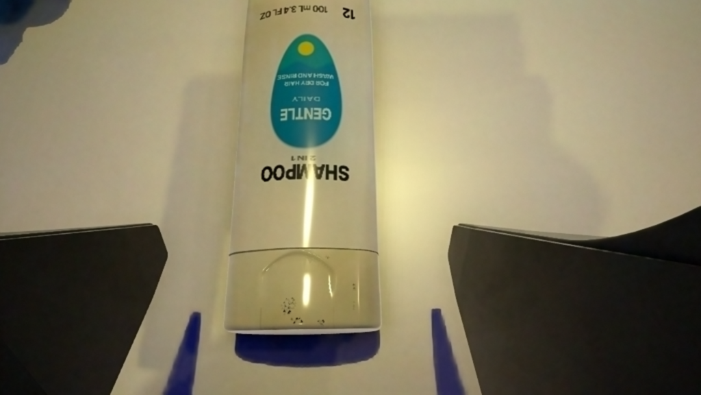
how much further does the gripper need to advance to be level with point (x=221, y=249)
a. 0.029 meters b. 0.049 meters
a
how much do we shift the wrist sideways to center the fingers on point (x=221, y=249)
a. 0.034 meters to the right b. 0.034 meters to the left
b
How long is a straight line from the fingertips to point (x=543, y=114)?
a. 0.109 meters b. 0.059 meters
a
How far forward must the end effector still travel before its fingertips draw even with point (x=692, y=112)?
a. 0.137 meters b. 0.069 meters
b
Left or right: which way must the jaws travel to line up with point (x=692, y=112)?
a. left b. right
b
